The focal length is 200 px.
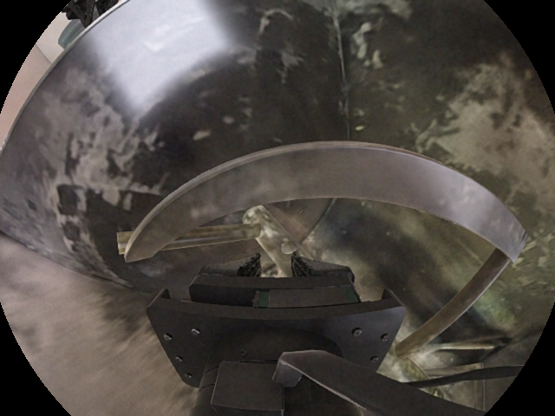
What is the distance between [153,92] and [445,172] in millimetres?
170

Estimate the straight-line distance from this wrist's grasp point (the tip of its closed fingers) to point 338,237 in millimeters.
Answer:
232

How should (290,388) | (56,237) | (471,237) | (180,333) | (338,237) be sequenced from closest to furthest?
(290,388) < (180,333) < (56,237) < (471,237) < (338,237)

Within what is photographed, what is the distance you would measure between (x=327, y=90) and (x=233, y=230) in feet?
0.595

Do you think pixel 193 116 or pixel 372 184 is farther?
pixel 193 116

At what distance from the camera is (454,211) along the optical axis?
0.070 m

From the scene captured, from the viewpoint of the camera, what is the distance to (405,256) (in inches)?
10.90

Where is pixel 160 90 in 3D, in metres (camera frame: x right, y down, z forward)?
(-0.078, -0.079, 0.103)

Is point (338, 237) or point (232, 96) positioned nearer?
point (232, 96)

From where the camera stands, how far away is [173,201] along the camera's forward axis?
78mm

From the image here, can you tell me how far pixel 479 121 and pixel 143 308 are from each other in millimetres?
392

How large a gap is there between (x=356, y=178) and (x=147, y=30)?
14.5cm

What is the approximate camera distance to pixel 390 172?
0.235 feet

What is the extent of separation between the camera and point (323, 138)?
0.795ft

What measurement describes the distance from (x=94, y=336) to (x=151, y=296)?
0.120 meters

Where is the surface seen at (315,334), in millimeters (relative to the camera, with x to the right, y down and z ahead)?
(13, 44, 60)

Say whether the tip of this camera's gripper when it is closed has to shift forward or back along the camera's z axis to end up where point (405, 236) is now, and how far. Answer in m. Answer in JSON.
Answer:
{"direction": "forward", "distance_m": 0.108}

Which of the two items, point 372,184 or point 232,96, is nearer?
point 372,184

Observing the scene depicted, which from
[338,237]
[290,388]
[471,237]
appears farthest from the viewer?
[338,237]

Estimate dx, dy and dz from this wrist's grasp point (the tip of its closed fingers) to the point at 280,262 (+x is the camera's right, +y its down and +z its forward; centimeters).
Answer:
(0.4, 1.0, 3.7)

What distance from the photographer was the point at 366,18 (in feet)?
0.363

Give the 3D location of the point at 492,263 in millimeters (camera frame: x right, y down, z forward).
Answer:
(151, 39, 79)

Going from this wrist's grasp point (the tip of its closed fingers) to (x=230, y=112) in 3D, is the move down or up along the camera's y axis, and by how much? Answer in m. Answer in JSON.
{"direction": "up", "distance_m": 0.123}

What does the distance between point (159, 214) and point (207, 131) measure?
9.3 cm

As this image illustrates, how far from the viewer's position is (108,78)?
7.4cm

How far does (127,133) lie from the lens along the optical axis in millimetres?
105

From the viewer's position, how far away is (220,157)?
0.173 m
